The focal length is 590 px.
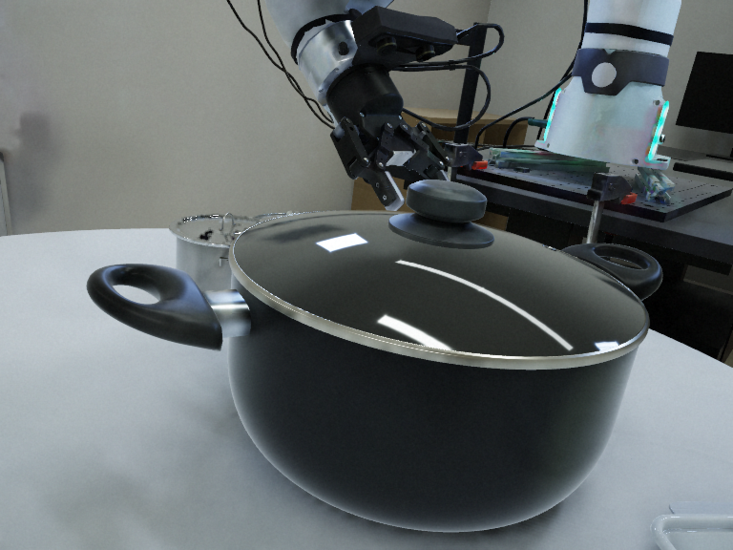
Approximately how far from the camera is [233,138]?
228.3 cm

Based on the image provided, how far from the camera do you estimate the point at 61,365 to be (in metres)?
0.407

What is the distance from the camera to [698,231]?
2.117 feet

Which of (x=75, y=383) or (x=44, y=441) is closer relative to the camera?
(x=44, y=441)

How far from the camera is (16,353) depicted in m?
0.414

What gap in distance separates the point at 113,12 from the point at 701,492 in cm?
194.3

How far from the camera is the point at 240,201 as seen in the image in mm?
2413

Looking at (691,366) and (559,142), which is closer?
(691,366)

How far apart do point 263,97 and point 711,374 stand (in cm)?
210.5

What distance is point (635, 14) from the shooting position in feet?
2.419

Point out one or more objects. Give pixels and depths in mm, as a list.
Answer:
- black pot (368, 446): 267 mm

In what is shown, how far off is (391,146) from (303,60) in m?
0.141

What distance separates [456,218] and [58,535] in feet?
0.820

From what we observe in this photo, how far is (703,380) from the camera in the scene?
514mm

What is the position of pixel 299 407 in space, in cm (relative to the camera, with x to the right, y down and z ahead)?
(-3.2, 6.2, 27.9)

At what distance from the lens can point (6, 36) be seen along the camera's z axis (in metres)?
1.571

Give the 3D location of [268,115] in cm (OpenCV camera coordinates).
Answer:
(-39.6, -64.7, 238.9)

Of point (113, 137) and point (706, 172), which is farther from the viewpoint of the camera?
point (113, 137)
